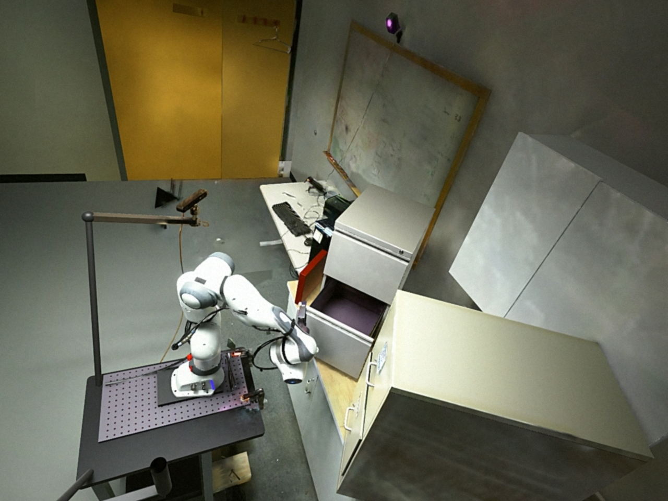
The keyboard seen at (289, 213) and the red rectangular block seen at (312, 279): which one is nearer to the camera?
[A] the red rectangular block
[B] the keyboard
A
Tell me which of the spot at (522, 228) and the spot at (363, 420) sits nearer to the lens.
[A] the spot at (363, 420)
[B] the spot at (522, 228)
A
Tell me the distance between the camera and the spot at (398, 480).
[A] 90 cm
[B] 129 cm
[C] 63 cm
B
Estimate the true distance between the keyboard seen at (289, 213) and the red rectangular block seen at (312, 279).
[A] 74 cm
[B] 113 cm
B
What's the camera depth reading for the spot at (496, 234)?
[A] 161 cm
[B] 237 cm
A
Which is closer to the camera if you compare the spot at (337, 305) and the spot at (511, 489)?
[A] the spot at (511, 489)
[B] the spot at (337, 305)
A
Depth estimate for the spot at (132, 373), please.
[A] 164 cm
[B] 315 cm
[C] 86 cm
A
What distance separates the spot at (522, 228) from the spot at (132, 373)?
[A] 91 cm
[B] 178 cm
B
